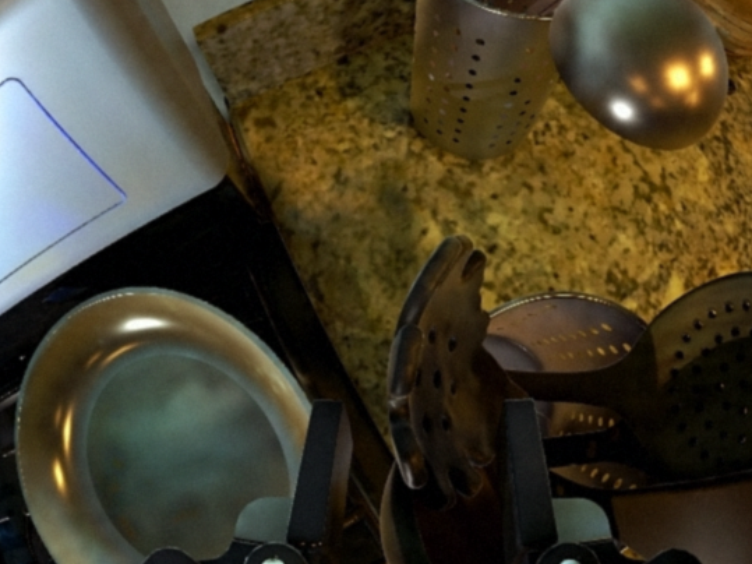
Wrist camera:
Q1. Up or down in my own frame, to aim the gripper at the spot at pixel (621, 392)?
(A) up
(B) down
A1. B

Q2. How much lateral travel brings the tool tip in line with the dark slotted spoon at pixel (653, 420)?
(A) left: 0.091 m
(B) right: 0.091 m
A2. B

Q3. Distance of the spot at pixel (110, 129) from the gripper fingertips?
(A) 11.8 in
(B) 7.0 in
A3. B

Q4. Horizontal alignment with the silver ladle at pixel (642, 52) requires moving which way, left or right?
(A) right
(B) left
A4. A

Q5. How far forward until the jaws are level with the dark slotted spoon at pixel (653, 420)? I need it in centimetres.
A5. 2.5 cm

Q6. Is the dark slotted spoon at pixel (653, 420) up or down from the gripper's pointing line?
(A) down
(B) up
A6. A

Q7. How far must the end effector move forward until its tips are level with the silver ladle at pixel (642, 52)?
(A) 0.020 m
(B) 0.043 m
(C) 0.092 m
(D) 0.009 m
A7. C

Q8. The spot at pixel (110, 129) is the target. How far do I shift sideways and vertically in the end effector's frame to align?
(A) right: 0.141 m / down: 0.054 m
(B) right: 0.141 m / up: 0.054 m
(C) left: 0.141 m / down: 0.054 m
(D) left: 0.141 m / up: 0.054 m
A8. D

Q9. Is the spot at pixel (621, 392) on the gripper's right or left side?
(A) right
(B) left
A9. A

